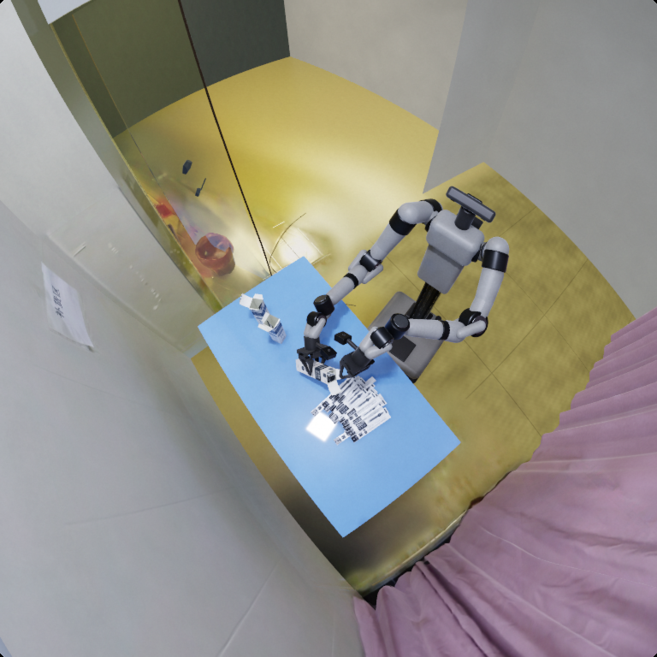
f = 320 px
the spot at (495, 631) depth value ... 66 cm.
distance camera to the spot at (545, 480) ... 135 cm.
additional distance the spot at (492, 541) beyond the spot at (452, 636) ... 49 cm.
